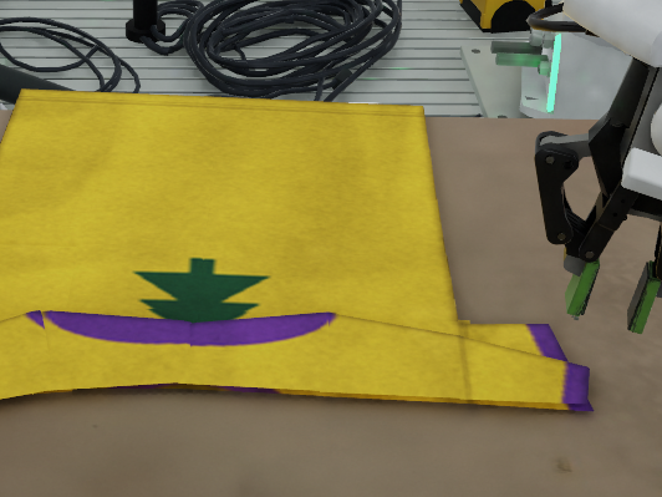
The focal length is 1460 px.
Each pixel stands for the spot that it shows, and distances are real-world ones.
The spot at (617,254) and the spot at (156,104): distance? Reply in plain English.
=> Best guess: 38.1 centimeters.
how far apart the spot at (461,189) and the spot at (41,330)
Reply in plain English.
=> Close to 34.4 centimeters.
Find the depth of the spot at (41,330). Reply in plain English.
=> Around 88.8 centimeters.
Give me the depth of the spot at (617,254). Reply in plain English.
=> Its depth is about 101.4 centimeters.
